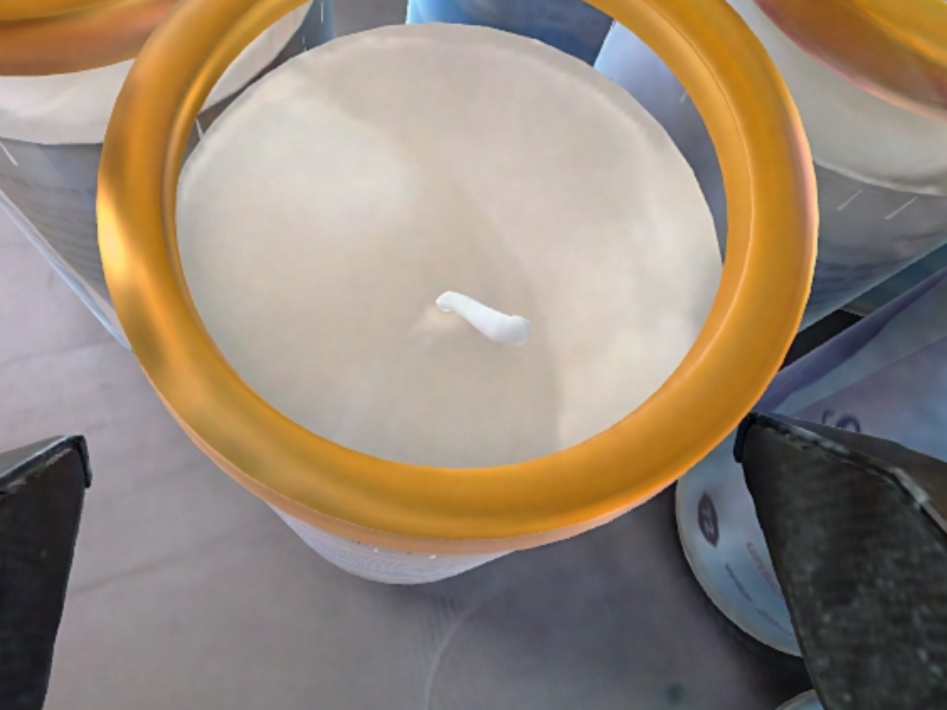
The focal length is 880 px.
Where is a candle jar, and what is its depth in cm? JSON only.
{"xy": [349, 219], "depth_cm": 11.0}
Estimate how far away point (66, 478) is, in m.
0.099
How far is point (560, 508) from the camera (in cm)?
7.5
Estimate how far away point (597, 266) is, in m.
0.107
